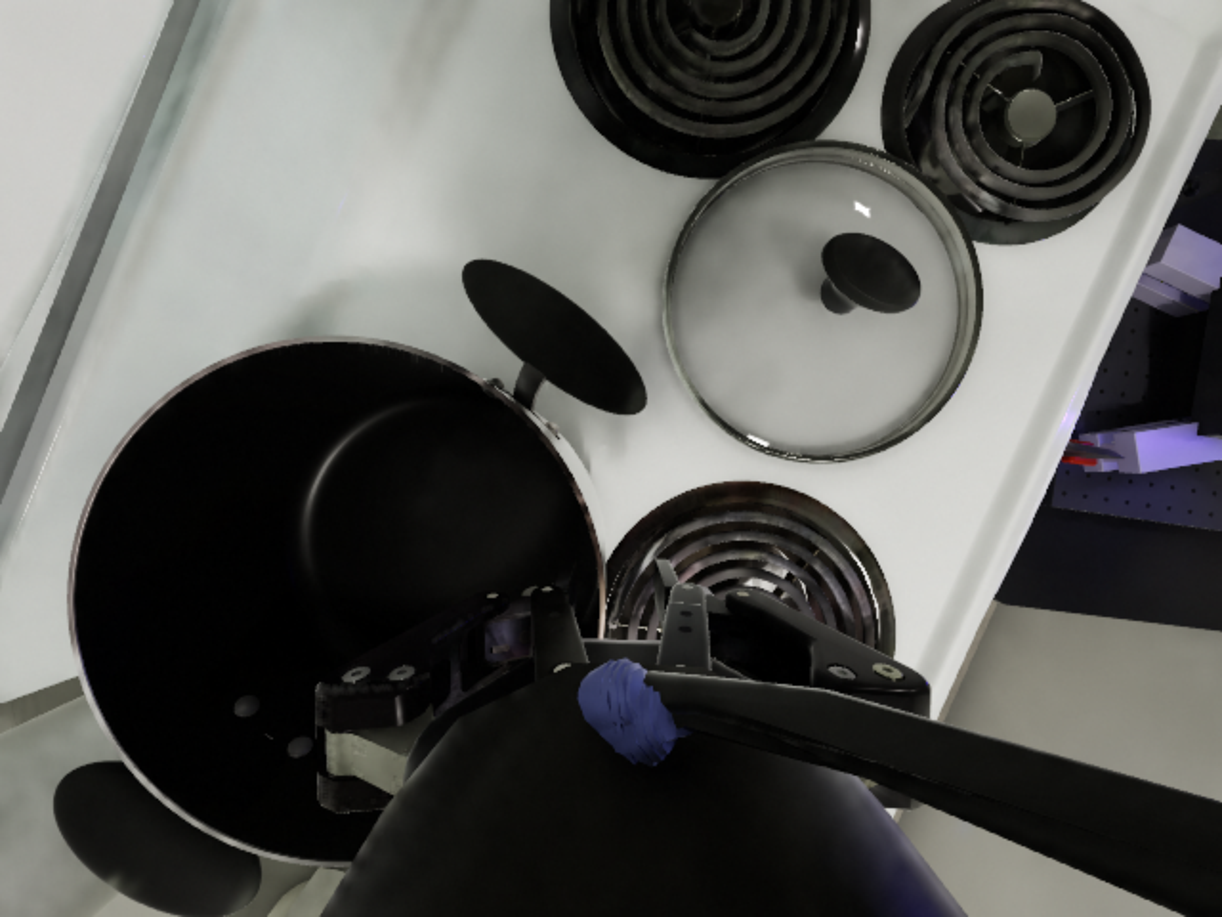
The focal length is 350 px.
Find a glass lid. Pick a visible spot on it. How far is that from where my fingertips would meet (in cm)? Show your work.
Where the fingertips would meet: at (616, 581), depth ≈ 17.7 cm
Glass lid: at (808, 298), depth ≈ 23.7 cm
Ahead = object depth - fingertip depth = 23.7 - 17.7 = 6.0 cm
Right of the fingertips ≈ 13.0 cm
Down from the fingertips ≈ -16.7 cm
Distance = √(ahead² + right² + down²) = √(6.0² + 13.0² + (-16.7)²) = 22.0 cm
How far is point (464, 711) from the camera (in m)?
0.073
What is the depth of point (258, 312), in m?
0.228
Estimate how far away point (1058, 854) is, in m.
0.017
